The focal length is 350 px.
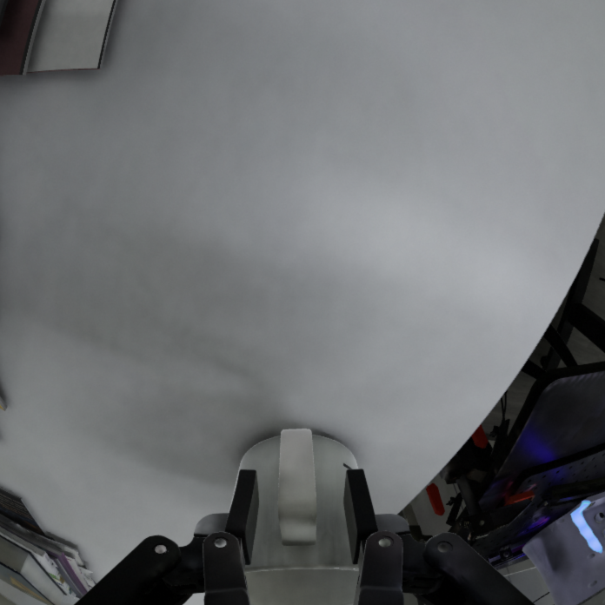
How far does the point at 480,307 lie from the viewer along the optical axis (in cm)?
16.4

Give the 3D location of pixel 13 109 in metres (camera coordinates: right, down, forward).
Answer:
(-0.142, -0.094, 0.108)

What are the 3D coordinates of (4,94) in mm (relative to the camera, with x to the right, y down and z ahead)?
(-148, -104, 103)

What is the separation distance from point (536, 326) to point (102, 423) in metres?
0.282

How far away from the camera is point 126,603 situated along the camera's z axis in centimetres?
6.0

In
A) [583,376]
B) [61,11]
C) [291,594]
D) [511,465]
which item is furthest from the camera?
[511,465]

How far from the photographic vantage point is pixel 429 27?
0.104 metres

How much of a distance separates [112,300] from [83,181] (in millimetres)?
61

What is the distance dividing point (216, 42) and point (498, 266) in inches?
6.46

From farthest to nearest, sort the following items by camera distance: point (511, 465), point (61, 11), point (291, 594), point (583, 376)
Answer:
point (511, 465) → point (583, 376) → point (291, 594) → point (61, 11)

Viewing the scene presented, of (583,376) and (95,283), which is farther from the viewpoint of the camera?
(583,376)

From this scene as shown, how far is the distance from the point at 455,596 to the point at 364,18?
215 mm

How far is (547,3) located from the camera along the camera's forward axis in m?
0.091

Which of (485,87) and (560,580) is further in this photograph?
(560,580)

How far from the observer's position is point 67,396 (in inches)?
7.33

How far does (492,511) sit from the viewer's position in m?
0.326

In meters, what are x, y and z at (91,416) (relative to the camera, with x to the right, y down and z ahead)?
(-0.142, 0.077, 0.194)

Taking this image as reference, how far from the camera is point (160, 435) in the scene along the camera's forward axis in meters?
0.200

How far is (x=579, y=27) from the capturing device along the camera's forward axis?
0.094 meters

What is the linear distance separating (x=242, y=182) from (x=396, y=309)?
92mm

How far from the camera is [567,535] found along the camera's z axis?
31.2 centimetres

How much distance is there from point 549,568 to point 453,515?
0.226m

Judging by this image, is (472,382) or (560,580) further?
(560,580)
